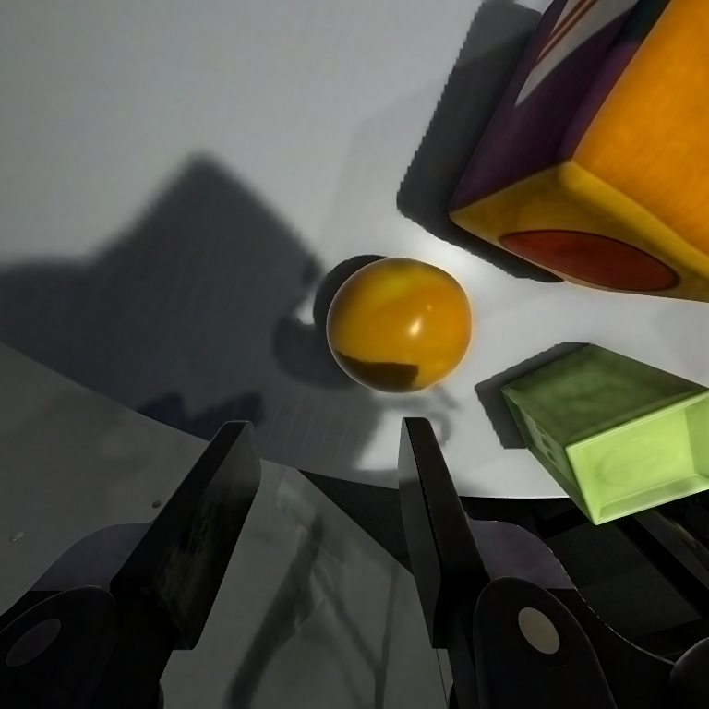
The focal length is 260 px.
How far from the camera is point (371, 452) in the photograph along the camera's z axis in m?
0.177

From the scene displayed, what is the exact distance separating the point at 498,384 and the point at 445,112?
13.7 centimetres

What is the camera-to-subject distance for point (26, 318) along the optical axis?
14.7 cm

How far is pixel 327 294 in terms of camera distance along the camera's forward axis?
139 mm

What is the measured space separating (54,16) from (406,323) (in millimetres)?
181

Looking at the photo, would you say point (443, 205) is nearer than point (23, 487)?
Yes

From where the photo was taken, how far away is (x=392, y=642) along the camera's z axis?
0.999 m

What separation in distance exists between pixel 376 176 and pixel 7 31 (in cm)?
15.5

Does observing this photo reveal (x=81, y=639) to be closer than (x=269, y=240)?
Yes

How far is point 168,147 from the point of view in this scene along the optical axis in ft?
0.384

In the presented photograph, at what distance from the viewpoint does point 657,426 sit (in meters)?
0.106

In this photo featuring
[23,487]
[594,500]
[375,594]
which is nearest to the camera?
[594,500]

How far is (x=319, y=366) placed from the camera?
6.09 inches

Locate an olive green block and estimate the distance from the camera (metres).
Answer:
(593, 400), 0.122 metres

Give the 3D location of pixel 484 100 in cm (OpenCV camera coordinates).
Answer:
(5.4, -10.6, 11.0)

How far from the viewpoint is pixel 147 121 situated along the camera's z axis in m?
0.114

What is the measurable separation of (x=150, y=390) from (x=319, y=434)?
4.25 inches

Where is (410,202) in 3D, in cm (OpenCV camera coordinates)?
(2.6, -7.1, 12.3)
